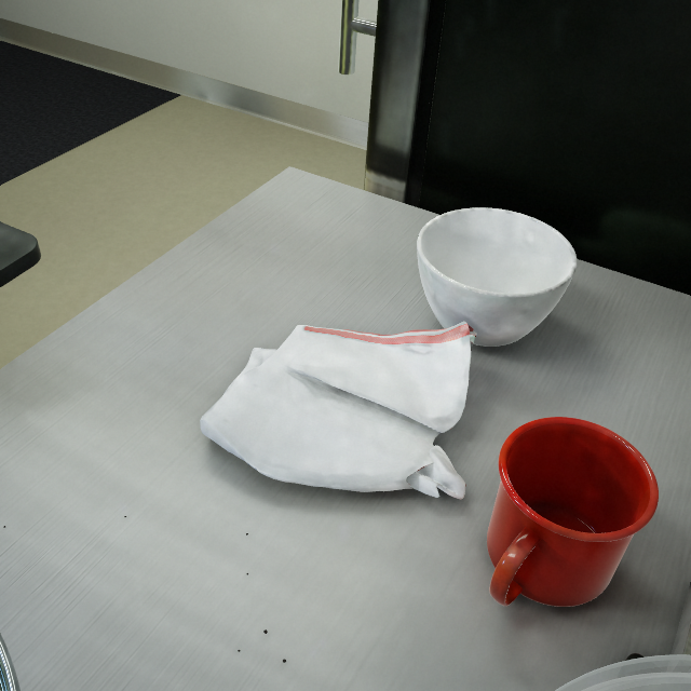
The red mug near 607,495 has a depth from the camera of 48.0 centimeters.
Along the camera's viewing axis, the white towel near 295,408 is 54.1 centimeters out.
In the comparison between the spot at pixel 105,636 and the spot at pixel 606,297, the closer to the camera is the spot at pixel 105,636.
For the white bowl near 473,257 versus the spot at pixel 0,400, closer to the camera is the spot at pixel 0,400.
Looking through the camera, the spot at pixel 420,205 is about 90.3 centimeters away.
